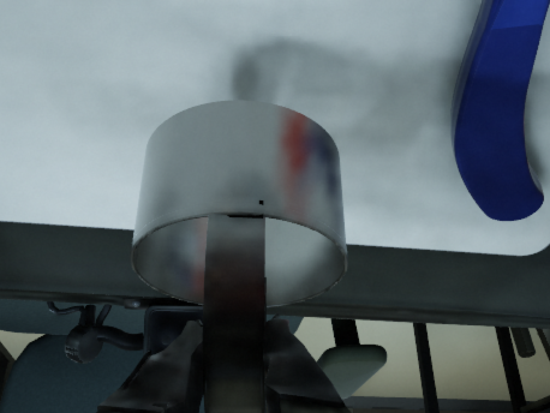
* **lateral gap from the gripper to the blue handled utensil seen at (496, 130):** Right 9 cm.
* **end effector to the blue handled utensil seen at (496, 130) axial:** 10 cm.
